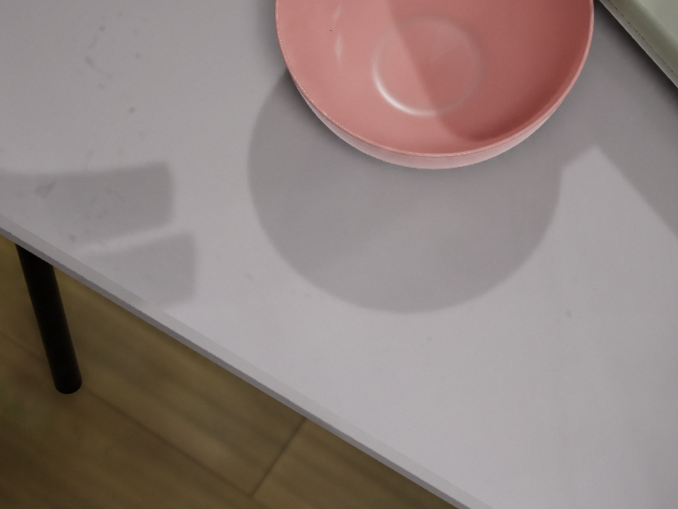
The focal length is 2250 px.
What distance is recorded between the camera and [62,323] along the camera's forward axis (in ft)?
5.44

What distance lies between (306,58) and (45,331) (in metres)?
0.75

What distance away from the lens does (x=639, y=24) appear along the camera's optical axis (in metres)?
0.93

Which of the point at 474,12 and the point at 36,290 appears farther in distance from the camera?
the point at 36,290

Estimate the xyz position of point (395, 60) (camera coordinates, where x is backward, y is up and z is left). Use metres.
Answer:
(-0.974, 0.084, -0.025)

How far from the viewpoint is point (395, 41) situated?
0.98 meters

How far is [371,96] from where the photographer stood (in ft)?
3.17

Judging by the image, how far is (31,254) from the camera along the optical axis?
157.4 cm

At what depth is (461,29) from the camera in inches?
38.56

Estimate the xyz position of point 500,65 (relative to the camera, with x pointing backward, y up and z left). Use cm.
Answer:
(-97.2, 8.1, -7.0)

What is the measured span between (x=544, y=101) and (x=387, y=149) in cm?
8.2

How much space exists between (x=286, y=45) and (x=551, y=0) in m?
0.12

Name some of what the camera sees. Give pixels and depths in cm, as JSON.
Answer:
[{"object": "furniture", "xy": [63, 356], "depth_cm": 168.8}]

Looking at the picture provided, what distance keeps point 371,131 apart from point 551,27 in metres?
0.09

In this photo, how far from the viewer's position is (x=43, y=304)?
5.337ft

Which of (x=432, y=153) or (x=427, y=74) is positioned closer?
(x=432, y=153)

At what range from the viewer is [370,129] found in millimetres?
956

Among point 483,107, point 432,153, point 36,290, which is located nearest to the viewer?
point 432,153
